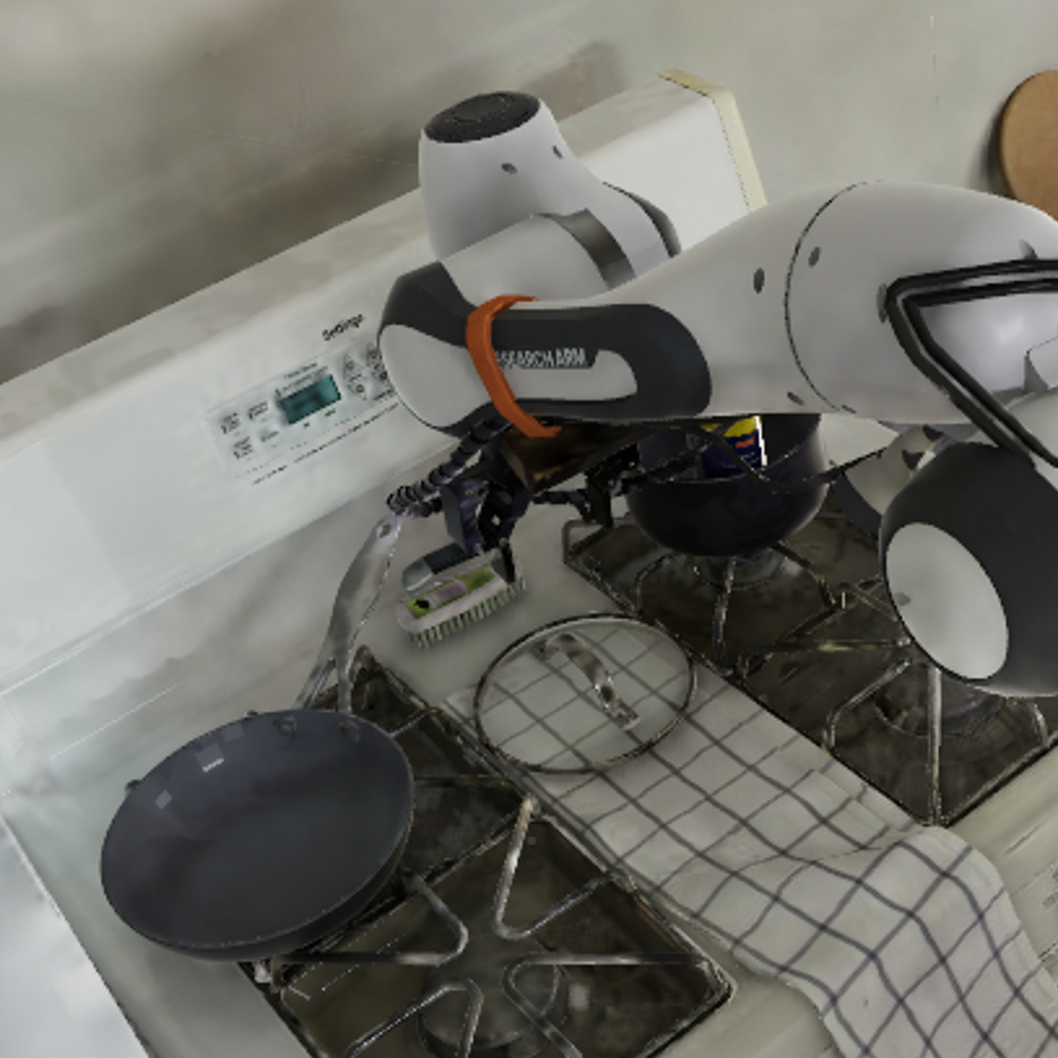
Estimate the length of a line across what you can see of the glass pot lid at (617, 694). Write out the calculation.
Real span: about 16.6 cm
Opposite edges: (476, 694), (694, 694)
Span in pixels = 694 - 476 = 218 px
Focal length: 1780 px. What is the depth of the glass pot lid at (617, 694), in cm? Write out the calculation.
Depth = focal length * real span / span in pixels = 1780 * 16.6 / 218 = 135.5 cm
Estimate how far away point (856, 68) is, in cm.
185.3
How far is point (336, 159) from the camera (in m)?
1.494
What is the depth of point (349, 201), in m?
1.519
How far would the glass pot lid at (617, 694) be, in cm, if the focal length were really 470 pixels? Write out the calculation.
Depth = focal length * real span / span in pixels = 470 * 16.6 / 218 = 35.8 cm
